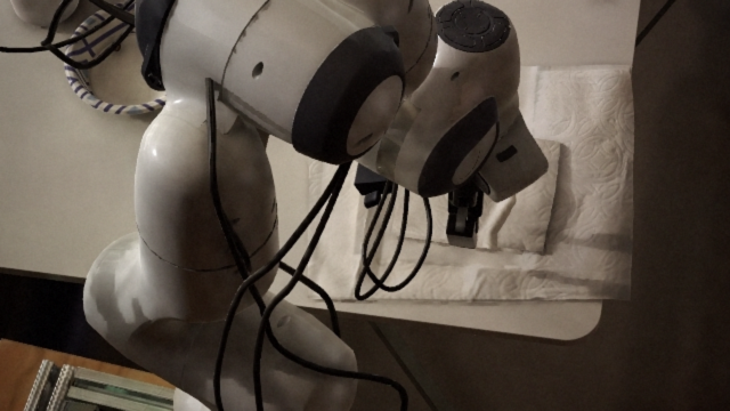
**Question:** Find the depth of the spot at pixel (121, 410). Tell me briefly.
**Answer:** Roughly 2.23m.

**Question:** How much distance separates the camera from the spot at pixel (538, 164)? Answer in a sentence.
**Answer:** It's 2.10m away.

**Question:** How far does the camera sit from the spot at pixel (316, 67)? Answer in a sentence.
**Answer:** I'd estimate 1.60m.

